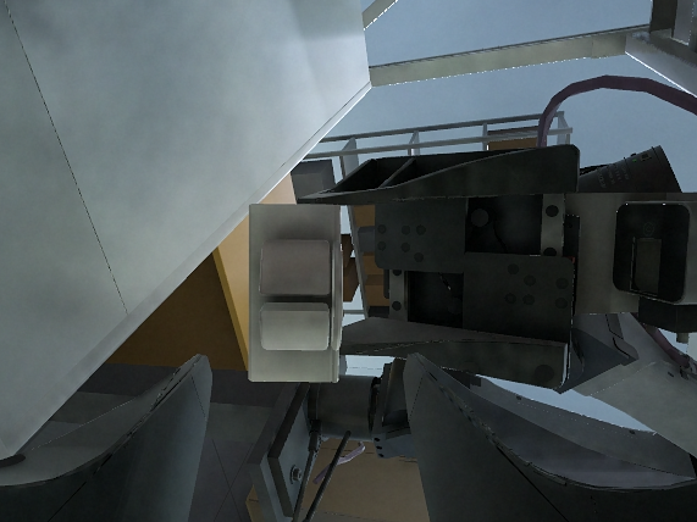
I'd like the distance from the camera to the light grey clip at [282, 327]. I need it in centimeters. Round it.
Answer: About 16 cm.
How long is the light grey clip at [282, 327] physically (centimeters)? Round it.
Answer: Best guess, 6 cm.
